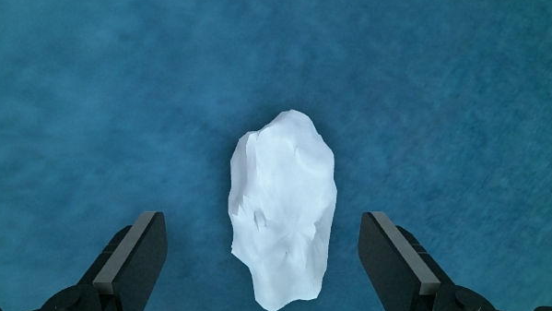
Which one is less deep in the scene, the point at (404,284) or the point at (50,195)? Depth-wise, of the point at (404,284) and the point at (50,195), the nearer is the point at (404,284).
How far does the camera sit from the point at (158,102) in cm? The depth of the point at (158,102) is 12.9 cm.
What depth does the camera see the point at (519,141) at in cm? By my estimate, the point at (519,141) is 18.1 cm from the camera.
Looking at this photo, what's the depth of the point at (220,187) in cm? Along the camera's viewing axis, the point at (220,187) is 14.5 cm out.
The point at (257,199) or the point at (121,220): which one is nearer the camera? In the depth comparison of the point at (257,199) and the point at (121,220), the closer one is the point at (257,199).
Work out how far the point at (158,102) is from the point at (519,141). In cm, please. The straight-line distance between the point at (158,102) and the point at (519,141) is 21.1 cm.
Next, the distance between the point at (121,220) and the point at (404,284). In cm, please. The Euclidean distance from the point at (121,220) to the point at (404,284) measures 12.6 cm.
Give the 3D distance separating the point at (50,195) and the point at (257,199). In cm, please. Measured in 3D, the distance from the point at (50,195) to the point at (257,199) is 10.2 cm.
